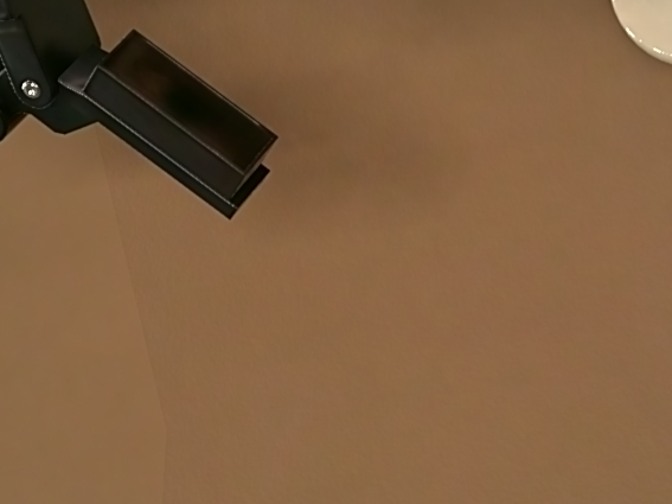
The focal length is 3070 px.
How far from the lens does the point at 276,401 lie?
87.7 centimetres

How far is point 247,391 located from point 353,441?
0.134 feet

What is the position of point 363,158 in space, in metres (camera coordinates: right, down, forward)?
(0.008, -0.027, 0.883)

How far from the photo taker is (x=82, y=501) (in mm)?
905

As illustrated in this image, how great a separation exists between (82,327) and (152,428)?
0.144 ft

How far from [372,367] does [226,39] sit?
4.75 inches

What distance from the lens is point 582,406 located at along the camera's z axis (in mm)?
824

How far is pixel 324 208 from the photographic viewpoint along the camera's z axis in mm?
886

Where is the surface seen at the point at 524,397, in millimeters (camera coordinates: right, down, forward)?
(51, 40, 834)

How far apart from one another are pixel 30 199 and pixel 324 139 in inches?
4.22

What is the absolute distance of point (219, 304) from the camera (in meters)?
0.897

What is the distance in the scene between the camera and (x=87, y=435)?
2.986 ft

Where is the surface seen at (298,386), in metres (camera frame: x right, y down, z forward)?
(-0.011, 0.038, 0.874)

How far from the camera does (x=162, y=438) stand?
895mm

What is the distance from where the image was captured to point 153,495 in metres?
0.891

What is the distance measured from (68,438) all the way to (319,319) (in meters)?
0.091

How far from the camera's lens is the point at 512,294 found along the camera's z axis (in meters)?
0.845

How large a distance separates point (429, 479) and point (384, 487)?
14 mm
